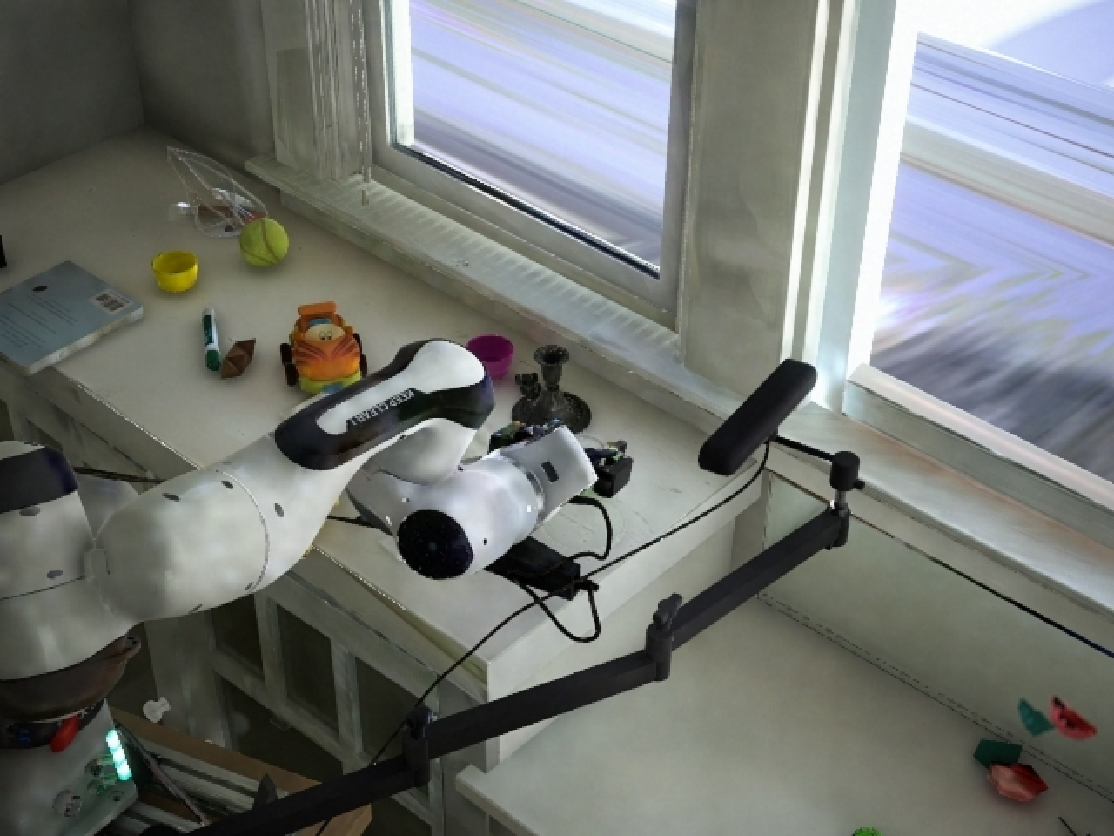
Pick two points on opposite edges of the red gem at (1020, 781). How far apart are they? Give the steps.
Actual size ~ 6.6 cm
Endpoints: (987, 775), (1049, 787)
Apparent size = sqrt((1049 - 987)**2 + (787 - 775)**2) = 63 px
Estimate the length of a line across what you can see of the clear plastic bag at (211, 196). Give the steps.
Actual size ~ 9.1 cm
Endpoints: (199, 229), (223, 167)
Apparent size = sqrt((223 - 199)**2 + (229 - 167)**2) = 66 px
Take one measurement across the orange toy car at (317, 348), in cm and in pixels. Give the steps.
Actual size ~ 9.8 cm
Endpoints: (280, 357), (359, 339)
Apparent size = sqrt((359 - 280)**2 + (357 - 339)**2) = 81 px
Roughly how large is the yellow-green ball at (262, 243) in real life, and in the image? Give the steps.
Actual size ~ 6.1 cm
Endpoints: (247, 259), (280, 226)
Apparent size = sqrt((280 - 247)**2 + (259 - 226)**2) = 47 px
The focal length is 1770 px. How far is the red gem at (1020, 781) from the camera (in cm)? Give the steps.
Distance = focal length * actual size / apparent size = 1770 * 6.6 / 63 = 185.4 cm
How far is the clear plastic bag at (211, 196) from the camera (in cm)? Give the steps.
Distance = focal length * actual size / apparent size = 1770 * 9.1 / 66 = 244.0 cm
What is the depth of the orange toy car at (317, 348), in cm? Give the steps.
Distance = focal length * actual size / apparent size = 1770 * 9.8 / 81 = 214.1 cm
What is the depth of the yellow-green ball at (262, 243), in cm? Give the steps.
Distance = focal length * actual size / apparent size = 1770 * 6.1 / 47 = 229.7 cm
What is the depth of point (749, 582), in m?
1.633
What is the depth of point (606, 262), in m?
2.130
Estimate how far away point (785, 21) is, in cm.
170.9
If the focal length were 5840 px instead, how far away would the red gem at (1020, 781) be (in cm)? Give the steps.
Distance = focal length * actual size / apparent size = 5840 * 6.6 / 63 = 611.8 cm
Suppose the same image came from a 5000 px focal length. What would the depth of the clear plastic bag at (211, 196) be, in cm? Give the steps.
Distance = focal length * actual size / apparent size = 5000 * 9.1 / 66 = 689.4 cm
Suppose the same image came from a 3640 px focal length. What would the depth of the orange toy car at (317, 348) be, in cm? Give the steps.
Distance = focal length * actual size / apparent size = 3640 * 9.8 / 81 = 440.4 cm
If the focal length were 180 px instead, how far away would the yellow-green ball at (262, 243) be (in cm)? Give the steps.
Distance = focal length * actual size / apparent size = 180 * 6.1 / 47 = 23.4 cm
